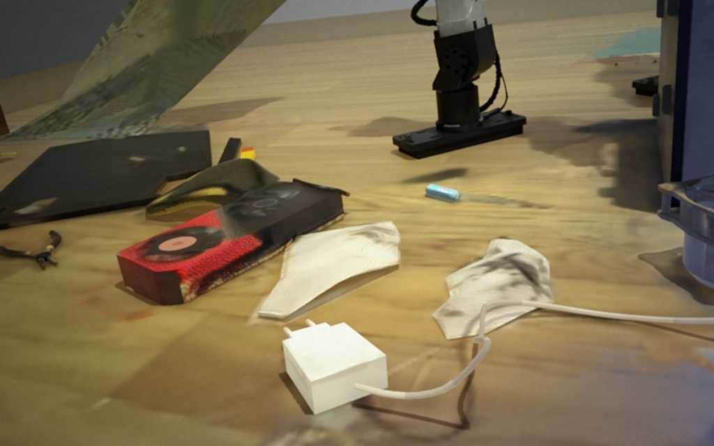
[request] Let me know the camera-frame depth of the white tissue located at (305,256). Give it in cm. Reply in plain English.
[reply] Looking through the camera, the white tissue located at (305,256) is about 62.0cm away.
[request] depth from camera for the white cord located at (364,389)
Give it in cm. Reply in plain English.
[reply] From where the picture was taken, the white cord located at (364,389) is about 41.5cm away.
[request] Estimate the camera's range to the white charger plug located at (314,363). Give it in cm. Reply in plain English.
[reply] In camera coordinates, the white charger plug located at (314,363) has a depth of 42.9cm.
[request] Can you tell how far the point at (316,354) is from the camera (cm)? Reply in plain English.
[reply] Looking through the camera, the point at (316,354) is about 43.9cm away.
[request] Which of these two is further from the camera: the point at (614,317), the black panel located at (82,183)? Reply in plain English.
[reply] Of the two, the point at (614,317) and the black panel located at (82,183), the farther is the black panel located at (82,183).
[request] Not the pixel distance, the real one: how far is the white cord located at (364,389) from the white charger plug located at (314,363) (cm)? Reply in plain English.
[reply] The white charger plug located at (314,363) lies at a distance from the white cord located at (364,389) of about 3.8cm.
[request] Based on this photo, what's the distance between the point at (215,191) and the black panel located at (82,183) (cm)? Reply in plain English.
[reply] The real-world distance between the point at (215,191) and the black panel located at (82,183) is approximately 34.1cm.
